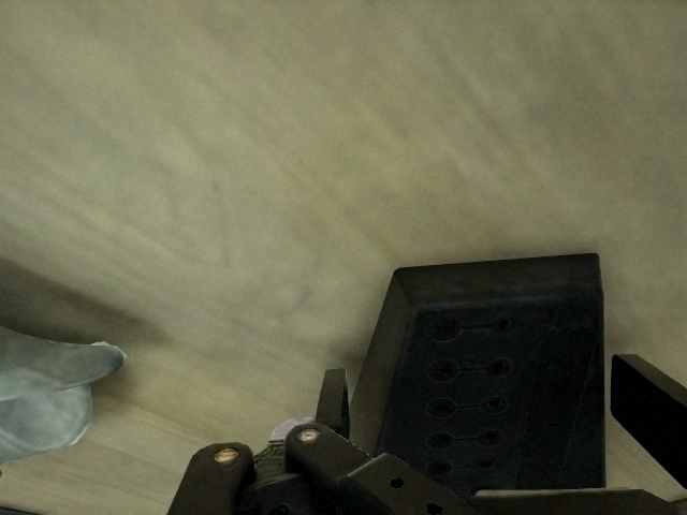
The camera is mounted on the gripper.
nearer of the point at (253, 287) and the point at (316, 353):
The point at (253, 287)
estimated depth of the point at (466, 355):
12.8 centimeters
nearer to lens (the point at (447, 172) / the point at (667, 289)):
The point at (447, 172)
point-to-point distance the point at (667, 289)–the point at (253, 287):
12.5 centimeters
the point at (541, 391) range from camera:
13.5 centimeters
